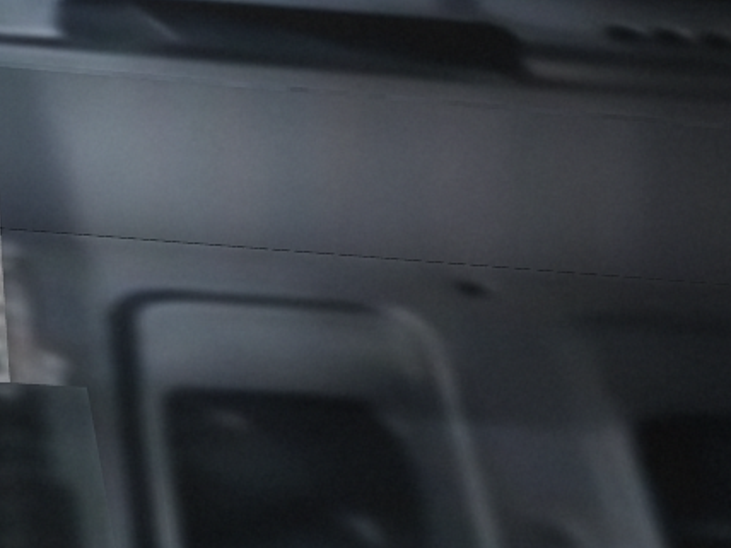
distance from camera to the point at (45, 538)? Roughly 24.8 cm.
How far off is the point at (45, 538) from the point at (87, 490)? It comes to 0.8 cm.
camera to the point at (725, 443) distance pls About 31.1 cm.
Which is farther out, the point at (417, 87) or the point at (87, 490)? The point at (417, 87), I'd say.
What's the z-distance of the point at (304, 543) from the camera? Maybe 28.5 cm.
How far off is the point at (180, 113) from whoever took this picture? It's about 31.5 cm away.
